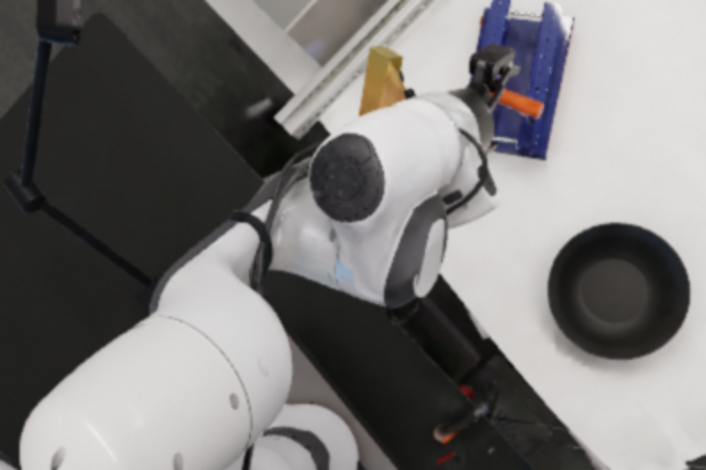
Width-wise, the black bowl at (623, 267) comes in at 16.9 cm.
